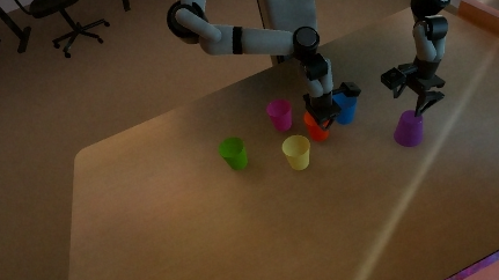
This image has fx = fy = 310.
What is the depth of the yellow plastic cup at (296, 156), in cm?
91.2
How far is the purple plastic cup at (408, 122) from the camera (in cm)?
87.1
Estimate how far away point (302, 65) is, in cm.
75.1
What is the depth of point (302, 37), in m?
0.72
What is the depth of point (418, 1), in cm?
69.1
